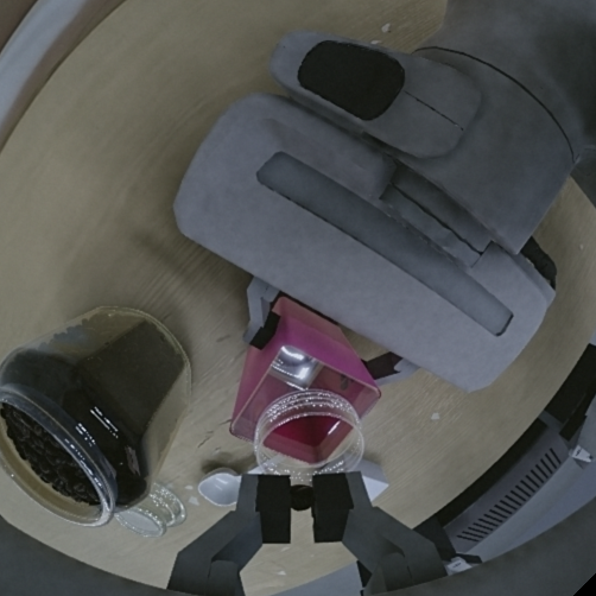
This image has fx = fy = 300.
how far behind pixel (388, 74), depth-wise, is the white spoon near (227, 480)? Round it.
0.19 m
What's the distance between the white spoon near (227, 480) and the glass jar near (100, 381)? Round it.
0.20 m
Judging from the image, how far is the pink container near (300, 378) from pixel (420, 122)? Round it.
0.10 m
